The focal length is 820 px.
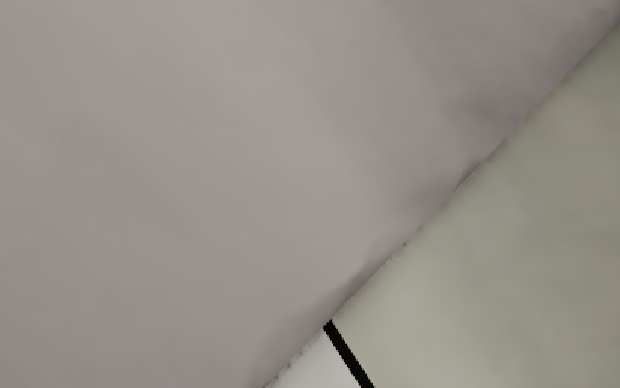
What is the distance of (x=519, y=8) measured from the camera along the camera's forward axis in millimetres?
153

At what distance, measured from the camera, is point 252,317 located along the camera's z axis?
4.63 inches

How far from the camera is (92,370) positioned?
10.9 centimetres

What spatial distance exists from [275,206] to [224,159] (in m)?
0.011

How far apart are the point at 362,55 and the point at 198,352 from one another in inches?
2.30

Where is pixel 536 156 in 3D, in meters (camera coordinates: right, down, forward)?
(0.038, -0.006, 0.145)

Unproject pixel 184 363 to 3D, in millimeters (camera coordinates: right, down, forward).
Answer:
(-17, 24, 113)

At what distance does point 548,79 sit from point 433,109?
2.5cm

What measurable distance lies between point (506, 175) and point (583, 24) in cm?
3.4

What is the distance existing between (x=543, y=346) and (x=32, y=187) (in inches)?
3.22

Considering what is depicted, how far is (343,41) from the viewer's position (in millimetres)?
142

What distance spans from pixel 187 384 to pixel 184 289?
0.014 m

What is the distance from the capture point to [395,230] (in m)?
0.130

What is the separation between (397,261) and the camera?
13.1cm

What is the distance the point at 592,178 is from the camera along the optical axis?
14.6cm

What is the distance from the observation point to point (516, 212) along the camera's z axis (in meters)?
0.140

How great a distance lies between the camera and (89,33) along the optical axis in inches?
5.18

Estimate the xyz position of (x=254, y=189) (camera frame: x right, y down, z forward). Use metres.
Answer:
(-0.009, -0.001, 0.126)
